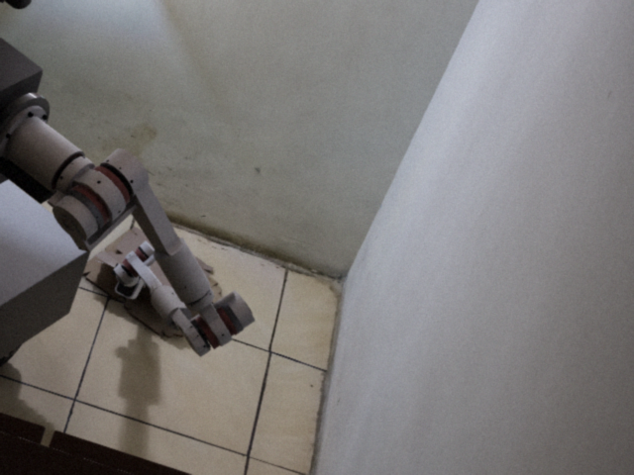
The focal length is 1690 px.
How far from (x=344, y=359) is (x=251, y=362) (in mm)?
237

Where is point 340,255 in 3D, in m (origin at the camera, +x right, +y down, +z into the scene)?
(0.058, 0.046, 4.218)

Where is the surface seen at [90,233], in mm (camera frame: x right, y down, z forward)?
(-406, -8, 3028)

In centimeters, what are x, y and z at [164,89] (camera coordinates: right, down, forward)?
(-35.7, -34.8, 396.5)

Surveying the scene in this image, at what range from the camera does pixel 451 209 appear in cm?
323.6

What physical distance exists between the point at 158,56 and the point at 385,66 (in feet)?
1.728

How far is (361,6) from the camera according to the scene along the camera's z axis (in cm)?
376.3

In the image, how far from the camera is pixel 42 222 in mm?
3473

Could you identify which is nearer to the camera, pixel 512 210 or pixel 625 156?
pixel 625 156

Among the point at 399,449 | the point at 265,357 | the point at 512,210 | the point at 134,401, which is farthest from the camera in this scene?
the point at 265,357

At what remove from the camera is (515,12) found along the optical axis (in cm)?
327.2

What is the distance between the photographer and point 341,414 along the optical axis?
365.5 cm

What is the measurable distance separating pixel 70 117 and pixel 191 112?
29.8 cm

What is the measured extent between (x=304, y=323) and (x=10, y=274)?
3.221 feet

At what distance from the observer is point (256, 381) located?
12.837ft

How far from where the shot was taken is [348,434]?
349.2 centimetres

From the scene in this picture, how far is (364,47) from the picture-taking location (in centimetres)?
383.0

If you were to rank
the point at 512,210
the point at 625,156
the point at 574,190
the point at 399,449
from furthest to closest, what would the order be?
the point at 399,449
the point at 512,210
the point at 574,190
the point at 625,156

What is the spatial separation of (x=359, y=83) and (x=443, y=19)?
0.860 feet

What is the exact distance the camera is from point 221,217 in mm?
4185

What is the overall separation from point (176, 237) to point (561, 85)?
846 mm

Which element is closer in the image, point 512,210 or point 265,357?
point 512,210

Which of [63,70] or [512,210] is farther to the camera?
[63,70]
